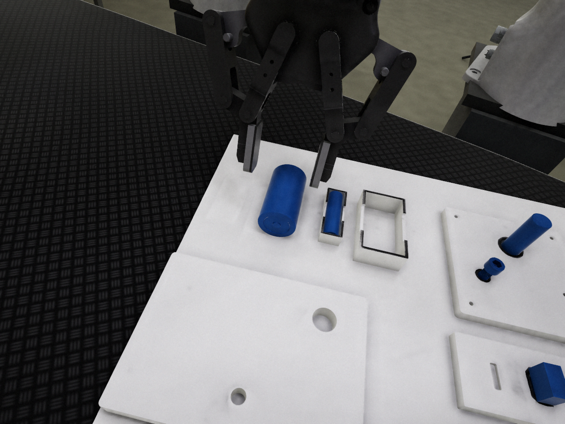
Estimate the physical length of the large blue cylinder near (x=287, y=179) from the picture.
66 millimetres, roughly.

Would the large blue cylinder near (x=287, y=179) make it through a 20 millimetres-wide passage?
No.

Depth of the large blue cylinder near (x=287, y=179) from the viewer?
293 millimetres.

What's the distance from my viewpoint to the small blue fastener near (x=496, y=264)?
Approximately 272 millimetres.

